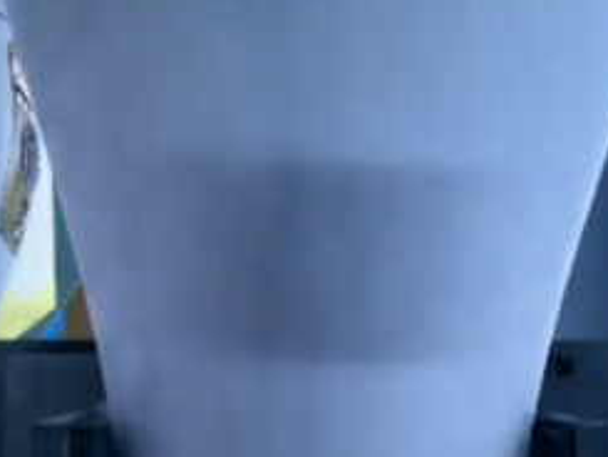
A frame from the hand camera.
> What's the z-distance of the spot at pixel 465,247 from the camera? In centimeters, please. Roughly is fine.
Around 11 centimeters.
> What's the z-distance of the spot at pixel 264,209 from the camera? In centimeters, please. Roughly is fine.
Around 11 centimeters.
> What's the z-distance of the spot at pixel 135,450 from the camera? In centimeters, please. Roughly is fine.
Around 13 centimeters.
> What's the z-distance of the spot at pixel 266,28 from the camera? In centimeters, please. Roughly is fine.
Around 10 centimeters.
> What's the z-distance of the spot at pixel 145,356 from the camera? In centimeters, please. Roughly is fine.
Around 12 centimeters.
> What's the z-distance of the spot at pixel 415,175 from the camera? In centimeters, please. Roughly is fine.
Around 11 centimeters.
